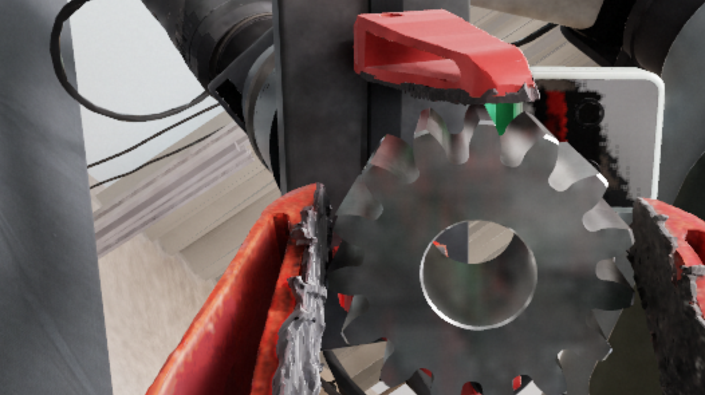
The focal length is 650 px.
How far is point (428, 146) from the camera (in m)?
0.09
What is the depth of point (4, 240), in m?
0.37
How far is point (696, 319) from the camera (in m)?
0.07
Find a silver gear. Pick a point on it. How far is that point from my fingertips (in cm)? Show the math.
Where the fingertips would meet: at (485, 228), depth ≈ 10.4 cm
Silver gear: at (550, 202), depth ≈ 8.7 cm
Forward = object depth - fingertip depth = 8.7 - 10.4 = -1.7 cm
Right of the fingertips ≈ 0.6 cm
Down from the fingertips ≈ -0.6 cm
Distance = √(forward² + right² + down²) = √((-1.7)² + 0.6² + (-0.6)²) = 1.9 cm
